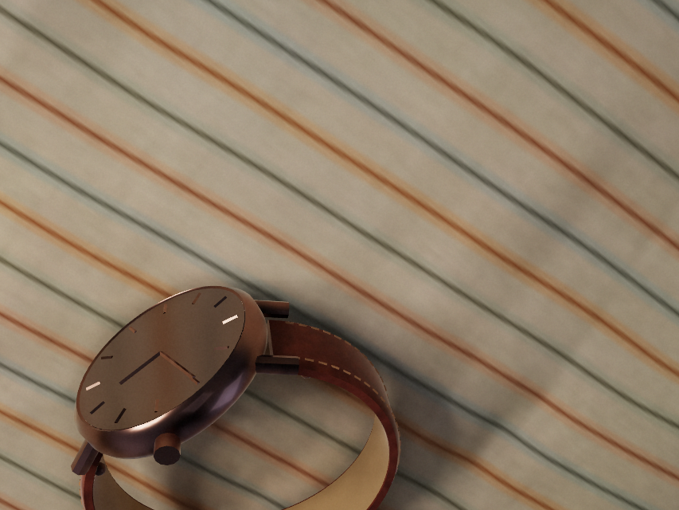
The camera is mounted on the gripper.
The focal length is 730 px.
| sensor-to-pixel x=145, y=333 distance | 119 millimeters |
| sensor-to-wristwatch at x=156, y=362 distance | 111 millimeters |
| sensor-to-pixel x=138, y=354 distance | 115 millimeters |
